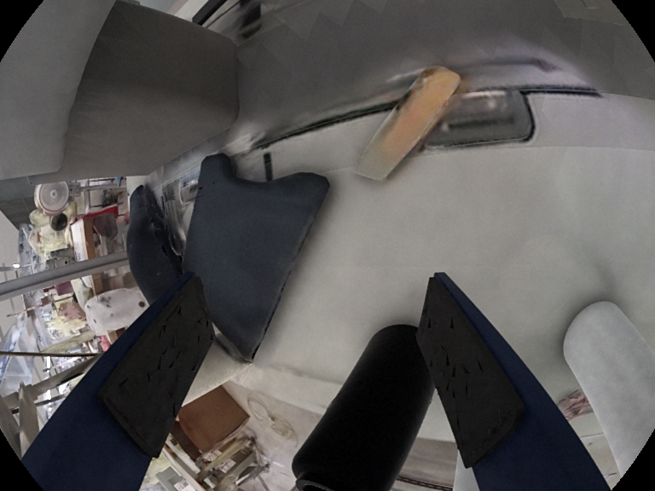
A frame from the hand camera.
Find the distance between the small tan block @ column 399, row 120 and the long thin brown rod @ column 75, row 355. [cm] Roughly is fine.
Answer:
47 cm
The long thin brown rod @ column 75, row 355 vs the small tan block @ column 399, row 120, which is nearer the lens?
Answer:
the small tan block
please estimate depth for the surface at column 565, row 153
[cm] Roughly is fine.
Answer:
9 cm
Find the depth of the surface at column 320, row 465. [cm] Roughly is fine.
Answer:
7 cm
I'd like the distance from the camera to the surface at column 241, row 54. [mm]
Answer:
182 mm
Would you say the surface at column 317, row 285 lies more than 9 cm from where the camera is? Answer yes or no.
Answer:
yes
